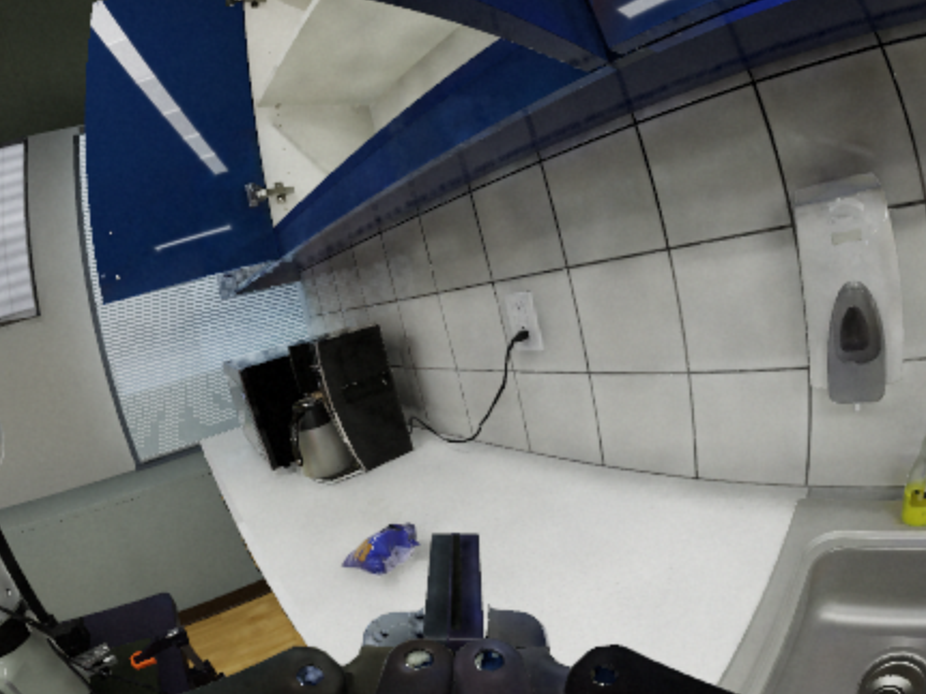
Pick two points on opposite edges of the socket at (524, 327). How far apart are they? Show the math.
Real span ≈ 12.1 cm
Endpoints: (517, 292), (530, 350)
Apparent span = √((530 - 517)² + (350 - 292)²) = 59 px
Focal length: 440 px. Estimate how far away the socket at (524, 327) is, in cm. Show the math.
Distance from the camera = focal length · real span / apparent span = 440 · 12.1 / 59 = 90.2 cm
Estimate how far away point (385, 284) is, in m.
1.272
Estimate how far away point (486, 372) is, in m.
1.008
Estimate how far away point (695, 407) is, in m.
0.618
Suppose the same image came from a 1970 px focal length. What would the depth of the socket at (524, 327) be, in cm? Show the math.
Distance from the camera = focal length · real span / apparent span = 1970 · 12.1 / 59 = 404.0 cm
